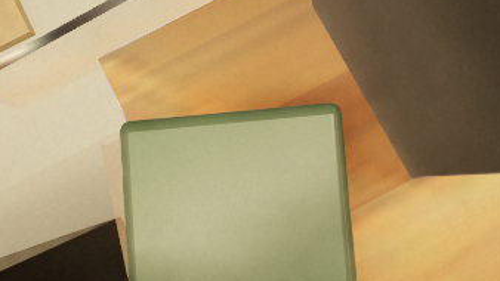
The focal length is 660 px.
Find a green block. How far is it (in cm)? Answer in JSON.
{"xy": [201, 271], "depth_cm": 8.5}
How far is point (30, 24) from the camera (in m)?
0.685
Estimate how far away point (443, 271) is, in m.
0.139
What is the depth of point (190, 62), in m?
0.143
